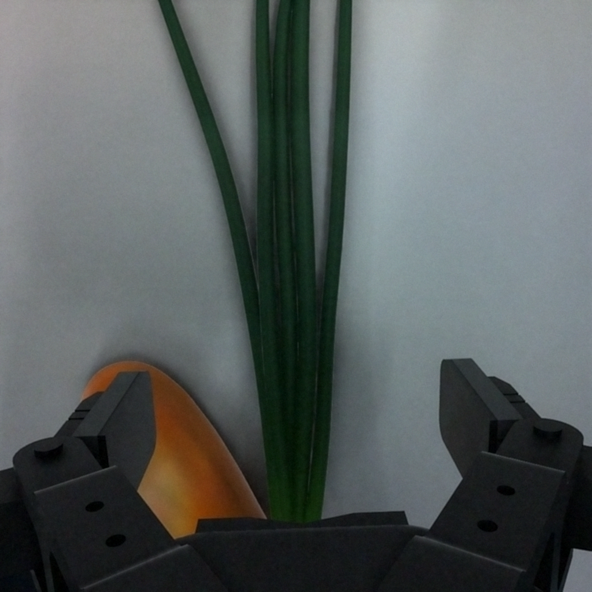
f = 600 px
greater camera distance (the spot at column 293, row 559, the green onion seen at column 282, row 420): The green onion seen at column 282, row 420
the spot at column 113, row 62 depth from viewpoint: 0.215 metres
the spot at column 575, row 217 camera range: 0.234 metres
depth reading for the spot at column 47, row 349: 0.242 metres
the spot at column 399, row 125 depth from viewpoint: 0.223 metres
